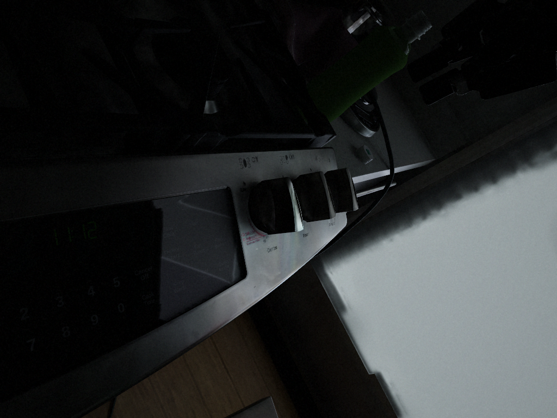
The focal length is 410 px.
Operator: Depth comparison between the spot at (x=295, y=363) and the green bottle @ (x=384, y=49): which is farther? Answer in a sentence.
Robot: Between the spot at (x=295, y=363) and the green bottle @ (x=384, y=49), the greater distance from the camera belongs to the spot at (x=295, y=363).
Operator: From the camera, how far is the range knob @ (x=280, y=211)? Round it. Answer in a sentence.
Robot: The scene depth at the range knob @ (x=280, y=211) is 38cm.
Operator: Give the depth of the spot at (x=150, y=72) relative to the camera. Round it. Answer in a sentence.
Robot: The spot at (x=150, y=72) appears at a camera distance of 44cm.
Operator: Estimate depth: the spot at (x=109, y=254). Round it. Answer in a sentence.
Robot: In camera coordinates, the spot at (x=109, y=254) has a depth of 26cm.
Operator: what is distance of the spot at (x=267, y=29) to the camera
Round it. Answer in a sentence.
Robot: The camera sees the spot at (x=267, y=29) at a depth of 58cm.
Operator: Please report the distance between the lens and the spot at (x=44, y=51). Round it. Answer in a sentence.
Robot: From the lens, the spot at (x=44, y=51) is about 35cm away.
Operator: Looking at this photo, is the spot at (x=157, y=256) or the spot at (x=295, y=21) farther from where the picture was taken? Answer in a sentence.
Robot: Of the spot at (x=157, y=256) and the spot at (x=295, y=21), the more remote from the camera is the spot at (x=295, y=21).
